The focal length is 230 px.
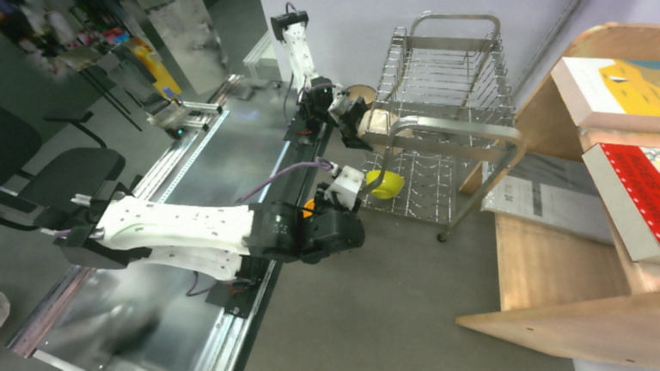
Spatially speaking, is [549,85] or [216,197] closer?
[549,85]

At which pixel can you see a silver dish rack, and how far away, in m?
(504,162), 0.369 m

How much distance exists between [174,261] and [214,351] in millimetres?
314

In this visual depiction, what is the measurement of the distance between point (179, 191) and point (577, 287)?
1077 millimetres

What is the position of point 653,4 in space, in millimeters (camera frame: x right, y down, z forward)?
(686, -384, 480)

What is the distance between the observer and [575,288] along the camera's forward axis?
0.385m

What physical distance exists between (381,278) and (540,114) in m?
0.517

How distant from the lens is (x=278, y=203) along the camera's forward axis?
1.174 ft

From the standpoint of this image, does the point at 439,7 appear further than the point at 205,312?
Yes

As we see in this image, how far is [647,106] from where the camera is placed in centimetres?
27.7

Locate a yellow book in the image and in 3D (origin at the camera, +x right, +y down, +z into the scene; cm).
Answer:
[586,86], at (34.6, -13.4, 30.5)

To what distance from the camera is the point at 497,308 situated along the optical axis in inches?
22.06

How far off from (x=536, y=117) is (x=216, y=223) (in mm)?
634

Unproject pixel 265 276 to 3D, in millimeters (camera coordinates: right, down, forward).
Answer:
(-182, 258, 644)

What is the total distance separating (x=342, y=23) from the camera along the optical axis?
880 mm

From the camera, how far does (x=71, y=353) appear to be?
575 millimetres

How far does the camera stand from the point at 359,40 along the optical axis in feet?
3.004

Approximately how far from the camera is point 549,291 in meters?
0.386

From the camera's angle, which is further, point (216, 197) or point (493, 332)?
point (216, 197)

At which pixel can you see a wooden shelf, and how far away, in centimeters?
[620, 300], 21.5 centimeters
